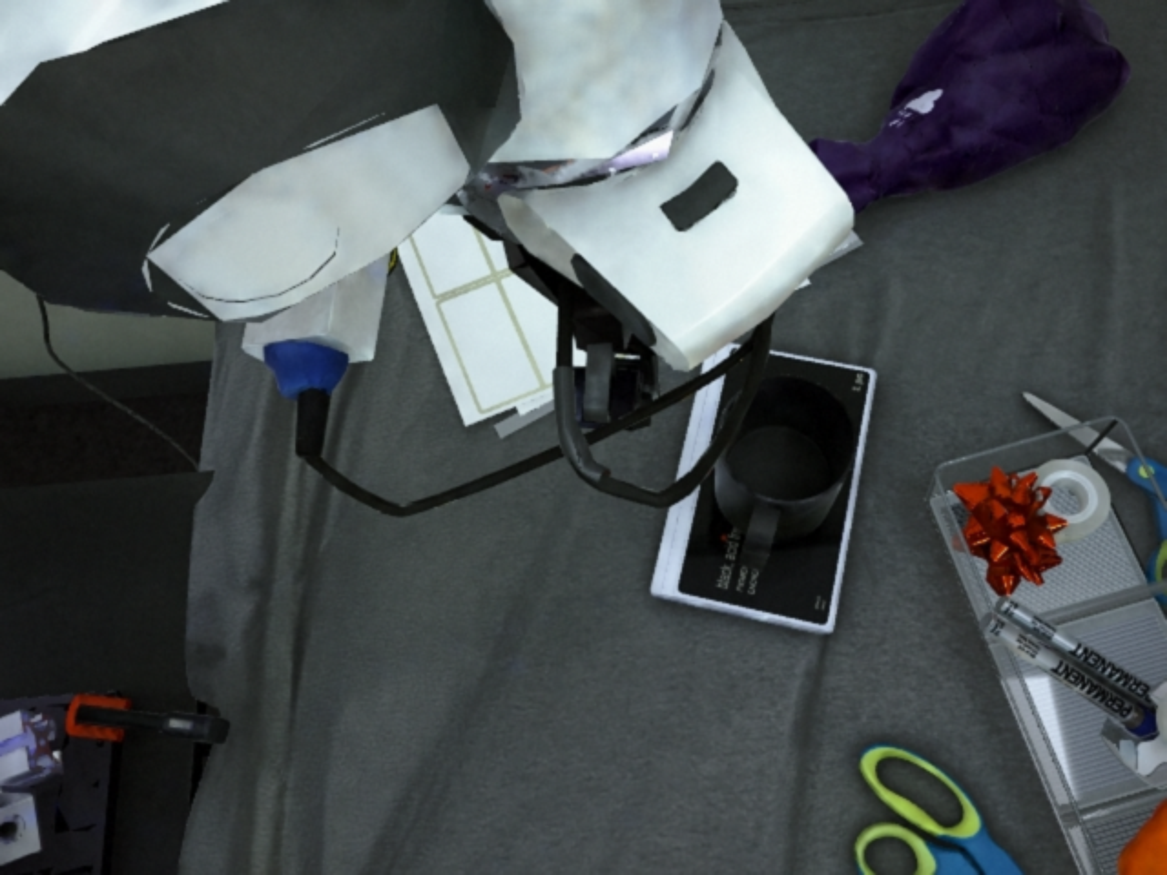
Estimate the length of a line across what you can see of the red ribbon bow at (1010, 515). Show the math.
Real size ≈ 6.1 cm
Endpoints: (992, 471), (1031, 563)
Size in pixels = √((1031 − 992)² + (563 − 471)²) = 100 px
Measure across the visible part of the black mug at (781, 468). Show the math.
Real size ≈ 10.3 cm
Endpoints: (745, 536), (826, 388)
Size in pixels = √((826 − 745)² + (536 − 388)²) = 169 px
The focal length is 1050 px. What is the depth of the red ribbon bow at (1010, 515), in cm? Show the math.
Distance = focal length × real size / size in pixels = 1050 × 6.1 / 100 = 64.0 cm
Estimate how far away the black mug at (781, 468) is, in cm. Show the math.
Distance = focal length × real size / size in pixels = 1050 × 10.3 / 169 = 64.0 cm
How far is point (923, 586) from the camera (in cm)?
70.6
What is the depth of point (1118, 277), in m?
0.771
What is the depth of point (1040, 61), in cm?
75.0
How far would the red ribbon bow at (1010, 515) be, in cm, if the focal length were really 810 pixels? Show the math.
Distance = focal length × real size / size in pixels = 810 × 6.1 / 100 = 49.4 cm
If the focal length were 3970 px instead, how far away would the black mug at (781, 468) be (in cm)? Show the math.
Distance = focal length × real size / size in pixels = 3970 × 10.3 / 169 = 242.0 cm
